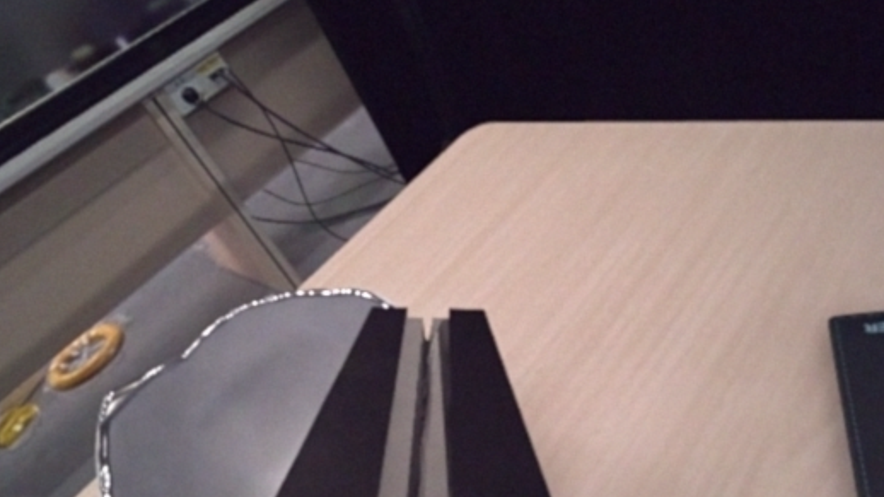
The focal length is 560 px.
Measured left/right from the fingertips, the surface at (864, 332) sits 164 millimetres right.
The gap between the jaw tips and the surface at (234, 368) is about 221 millimetres.
The depth of the surface at (864, 332) is 216 millimetres.
